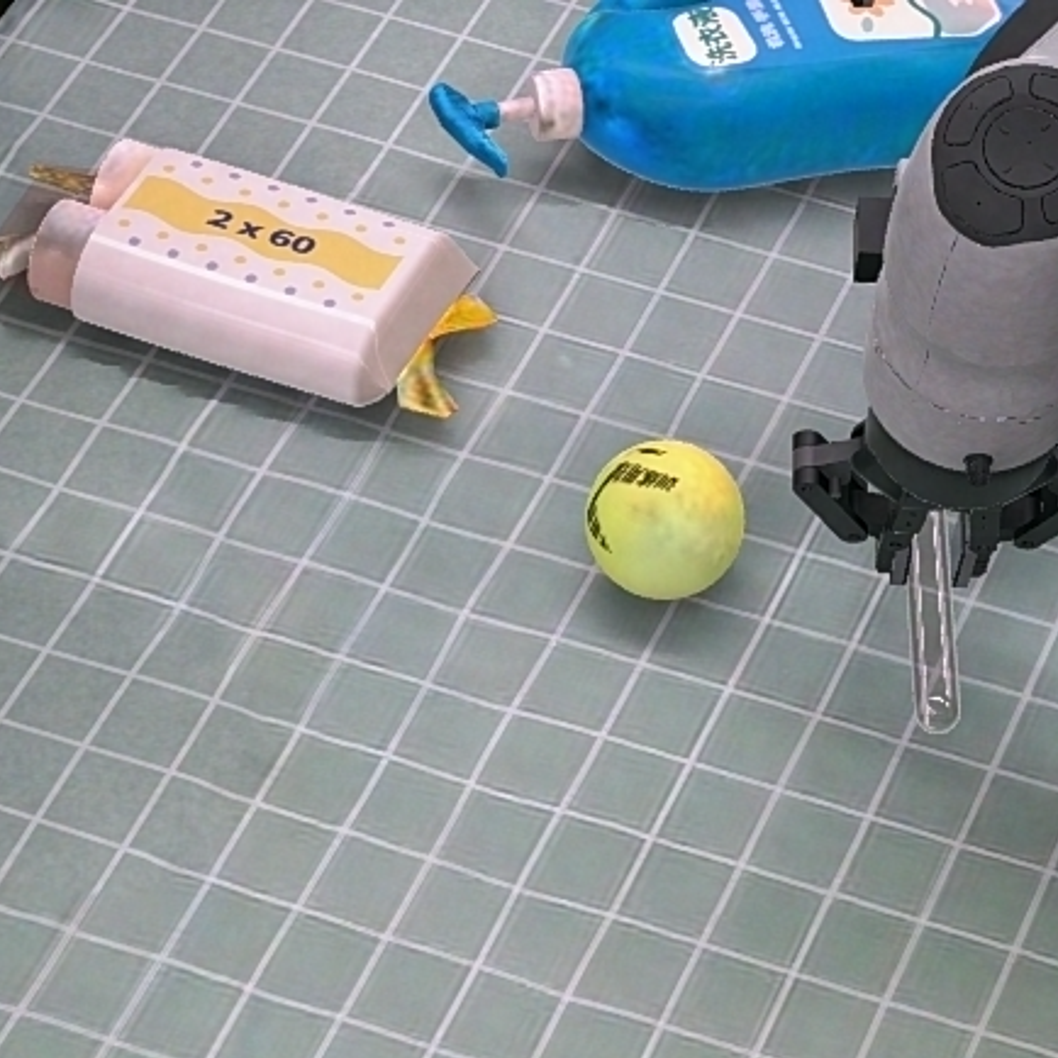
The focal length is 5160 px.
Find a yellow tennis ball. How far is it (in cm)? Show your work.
Pixel: (639, 532)
Edge pixels: (664, 441), (664, 599)
Apparent size = 599 - 441 = 158 px
Real size ≈ 6.6 cm
Depth = focal length * real size / apparent size = 5160 * 6.6 / 158 = 215.5 cm
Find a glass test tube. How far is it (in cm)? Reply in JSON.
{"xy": [932, 627], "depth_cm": 213.7}
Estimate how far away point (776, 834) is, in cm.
208.2
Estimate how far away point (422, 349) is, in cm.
225.2
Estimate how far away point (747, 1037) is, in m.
2.00
